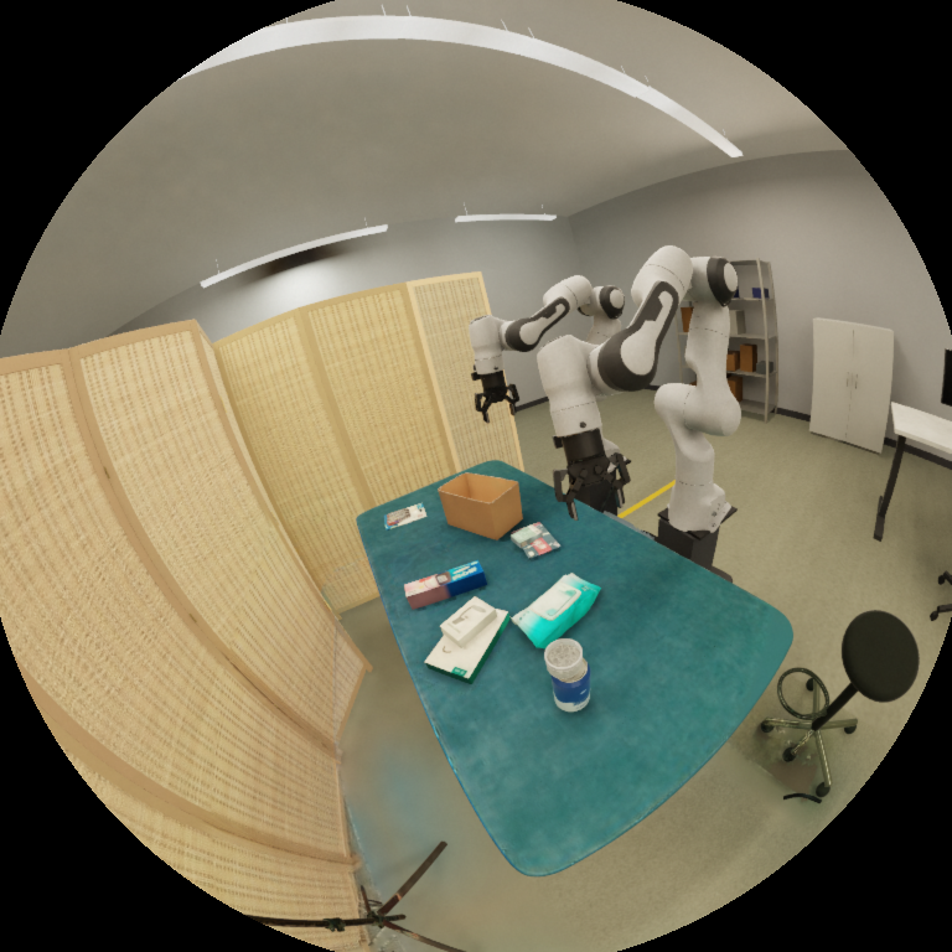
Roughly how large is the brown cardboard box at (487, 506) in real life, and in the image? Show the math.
Actual size ≈ 26.3 cm
Edges: (441, 499), (521, 512)
Size in the image = √((521 - 441)² + (512 - 499)²) = 81 px
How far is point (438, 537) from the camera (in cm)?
111.2
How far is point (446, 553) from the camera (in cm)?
102.0
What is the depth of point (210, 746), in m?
0.467
